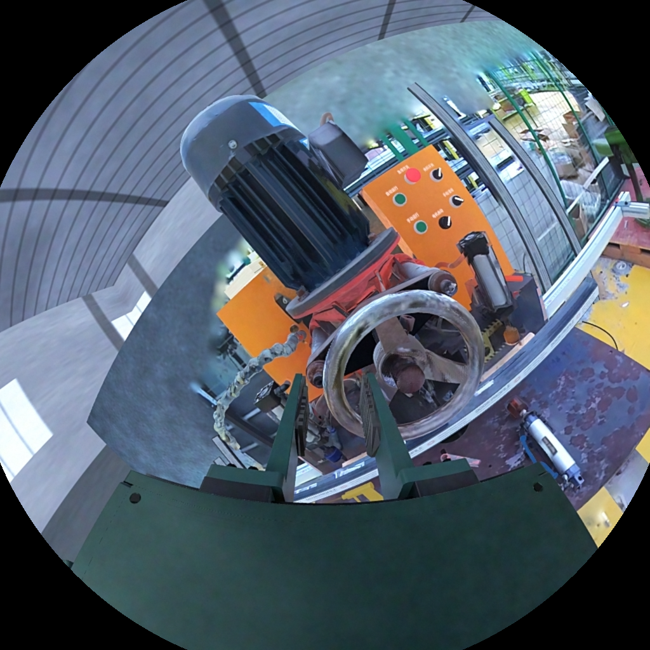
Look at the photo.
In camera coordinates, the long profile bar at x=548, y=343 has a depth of fourteen inches.
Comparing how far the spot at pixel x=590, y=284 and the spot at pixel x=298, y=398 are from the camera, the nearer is the spot at pixel x=298, y=398.
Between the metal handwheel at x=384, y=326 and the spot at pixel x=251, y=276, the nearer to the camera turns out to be the metal handwheel at x=384, y=326.
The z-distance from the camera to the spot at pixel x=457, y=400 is six inches.
